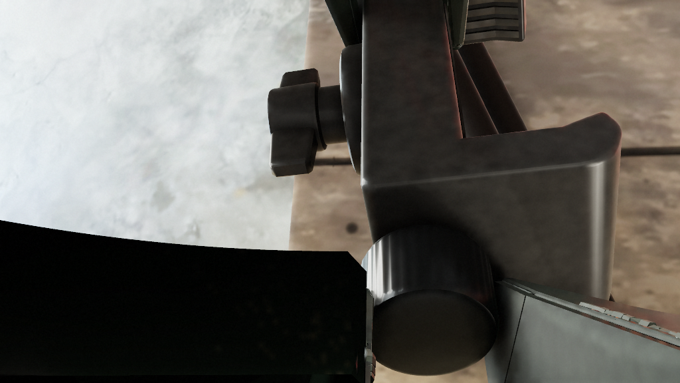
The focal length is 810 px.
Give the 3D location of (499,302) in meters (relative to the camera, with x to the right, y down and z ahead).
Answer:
(0.020, 0.014, 0.103)

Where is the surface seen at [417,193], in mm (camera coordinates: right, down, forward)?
(10, 0, 100)

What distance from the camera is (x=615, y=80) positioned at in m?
0.363

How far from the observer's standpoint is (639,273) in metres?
0.331

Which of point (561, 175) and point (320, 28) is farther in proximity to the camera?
point (320, 28)

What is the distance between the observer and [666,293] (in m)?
0.326

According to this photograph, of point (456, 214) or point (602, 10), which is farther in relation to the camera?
point (602, 10)

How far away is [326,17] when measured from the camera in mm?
408

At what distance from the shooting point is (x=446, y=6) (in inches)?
5.38

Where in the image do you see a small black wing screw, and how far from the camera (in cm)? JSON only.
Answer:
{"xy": [298, 109], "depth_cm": 13.5}

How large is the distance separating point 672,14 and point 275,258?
1.289 ft

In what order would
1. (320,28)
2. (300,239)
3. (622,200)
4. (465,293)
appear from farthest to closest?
(320,28) → (300,239) → (622,200) → (465,293)

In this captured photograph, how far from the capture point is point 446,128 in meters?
0.106

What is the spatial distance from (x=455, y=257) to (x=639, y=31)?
30.9cm

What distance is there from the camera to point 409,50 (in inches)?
4.81

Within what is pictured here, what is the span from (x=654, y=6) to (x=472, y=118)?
12.4 centimetres

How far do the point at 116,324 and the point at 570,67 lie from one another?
370mm

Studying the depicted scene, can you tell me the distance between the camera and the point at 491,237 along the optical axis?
0.105 m
